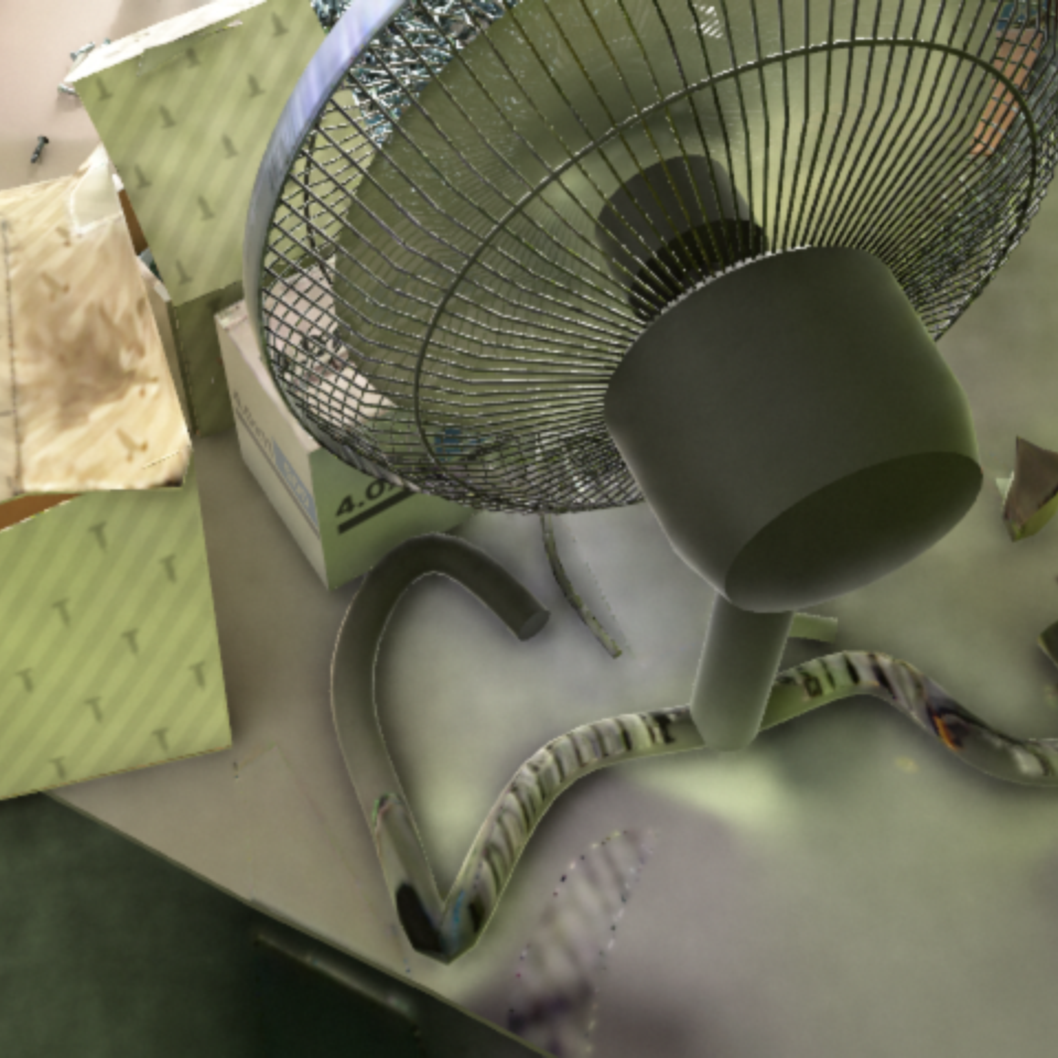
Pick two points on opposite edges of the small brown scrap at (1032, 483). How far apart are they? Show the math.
Physical span ≈ 4.2 cm
Endpoints: (1009, 533), (1049, 449)
Apparent span = √((1049 − 1009)² + (533 − 449)²) = 93 px
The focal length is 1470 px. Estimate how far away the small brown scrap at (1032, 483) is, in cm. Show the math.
Distance = focal length × physical span ÷ apparent span = 1470 × 4.2 ÷ 93 = 66.4 cm
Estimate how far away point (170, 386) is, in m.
0.594
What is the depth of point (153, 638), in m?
0.607
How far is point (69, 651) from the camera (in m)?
0.598
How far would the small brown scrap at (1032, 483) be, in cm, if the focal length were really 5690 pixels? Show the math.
Distance = focal length × physical span ÷ apparent span = 5690 × 4.2 ÷ 93 = 257.0 cm
